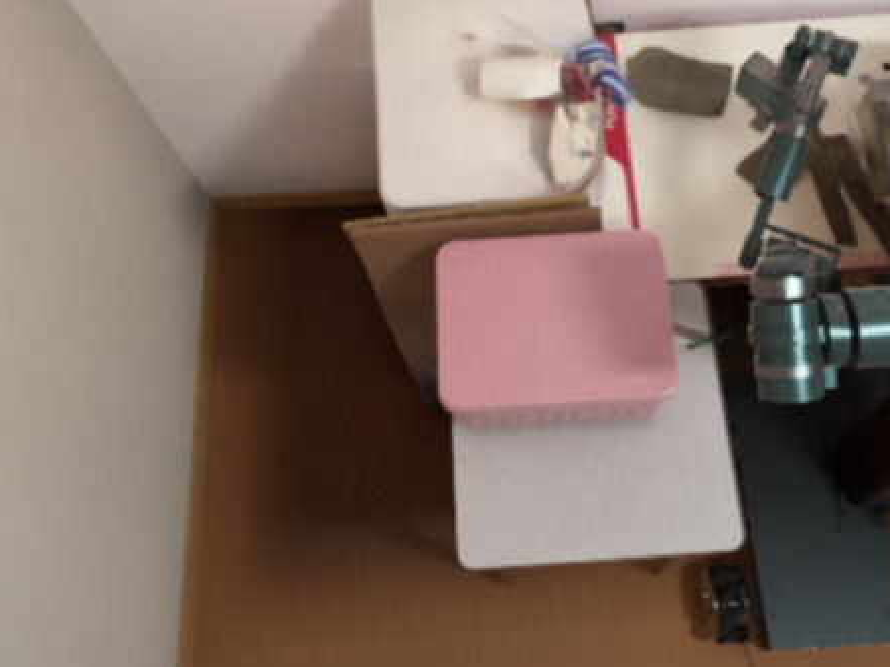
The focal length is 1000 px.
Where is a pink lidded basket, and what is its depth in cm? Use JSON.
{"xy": [532, 311], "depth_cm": 154.0}
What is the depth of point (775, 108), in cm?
169.2
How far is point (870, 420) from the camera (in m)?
1.88
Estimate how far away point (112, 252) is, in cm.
203.4
